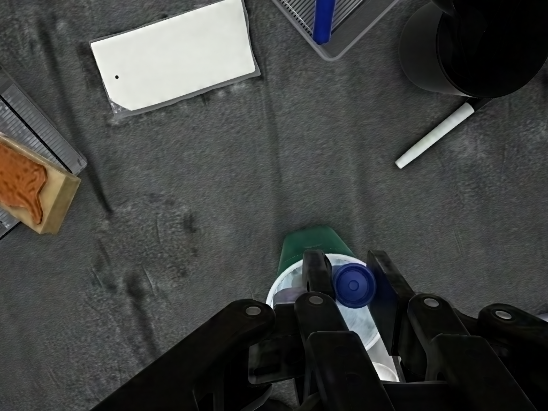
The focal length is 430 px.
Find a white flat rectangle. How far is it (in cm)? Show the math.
Position in the image: (200, 42)
Endpoints: (102, 81), (249, 35)
Span in the image = sqrt((249 - 102)**2 + (81 - 35)**2) = 154 px
Physical span ~ 13.8 cm
Distance from the camera = focal length * physical span / span in the image = 430 * 13.8 / 154 = 38.5 cm
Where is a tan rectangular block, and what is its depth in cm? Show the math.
Position in the image: (24, 191)
Endpoints: (10, 214), (43, 157)
Span in the image = sqrt((43 - 10)**2 + (214 - 157)**2) = 66 px
Physical span ~ 5.4 cm
Distance from the camera = focal length * physical span / span in the image = 430 * 5.4 / 66 = 35.2 cm
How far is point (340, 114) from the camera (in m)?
0.412
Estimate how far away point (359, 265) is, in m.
0.154
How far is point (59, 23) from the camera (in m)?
0.387
